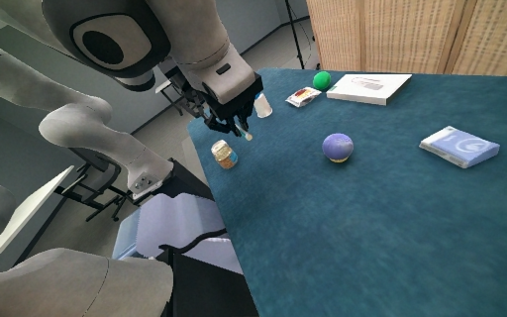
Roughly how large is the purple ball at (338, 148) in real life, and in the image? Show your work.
Physical span ≈ 5.8 cm
Opposite edges: (338, 133), (338, 160)
Apparent span = 160 - 133 = 27 px
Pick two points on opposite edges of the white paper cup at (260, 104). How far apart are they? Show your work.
Physical span ≈ 8.0 cm
Opposite edges: (257, 98), (266, 115)
Apparent span = √((266 - 257)² + (115 - 98)²) = 19 px
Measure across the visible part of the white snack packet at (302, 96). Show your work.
Physical span ≈ 9.6 cm
Opposite edges: (292, 103), (314, 89)
Apparent span = √((314 - 292)² + (103 - 89)²) = 26 px
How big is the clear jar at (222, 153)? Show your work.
Physical span ≈ 9.2 cm
Opposite edges: (216, 147), (234, 165)
Apparent span = √((234 - 216)² + (165 - 147)²) = 25 px
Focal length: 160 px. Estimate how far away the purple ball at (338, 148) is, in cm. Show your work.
Depth = focal length · physical span / apparent span = 160 · 5.8 / 27 = 34.4 cm
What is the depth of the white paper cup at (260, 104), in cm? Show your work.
Depth = focal length · physical span / apparent span = 160 · 8.0 / 19 = 67.4 cm
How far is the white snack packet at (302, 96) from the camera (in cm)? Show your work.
Depth = focal length · physical span / apparent span = 160 · 9.6 / 26 = 59.1 cm
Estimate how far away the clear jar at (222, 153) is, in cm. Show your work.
Depth = focal length · physical span / apparent span = 160 · 9.2 / 25 = 58.9 cm
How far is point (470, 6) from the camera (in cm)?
60.0
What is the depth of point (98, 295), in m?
0.263
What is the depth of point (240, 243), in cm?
36.7
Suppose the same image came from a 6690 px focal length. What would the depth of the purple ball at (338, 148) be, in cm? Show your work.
Depth = focal length · physical span / apparent span = 6690 · 5.8 / 27 = 1437.1 cm
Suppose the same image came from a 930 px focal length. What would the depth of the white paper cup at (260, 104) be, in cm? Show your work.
Depth = focal length · physical span / apparent span = 930 · 8.0 / 19 = 391.6 cm
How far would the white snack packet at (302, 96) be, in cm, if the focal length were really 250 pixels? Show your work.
Depth = focal length · physical span / apparent span = 250 · 9.6 / 26 = 92.3 cm
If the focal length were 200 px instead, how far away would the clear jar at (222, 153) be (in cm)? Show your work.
Depth = focal length · physical span / apparent span = 200 · 9.2 / 25 = 73.6 cm
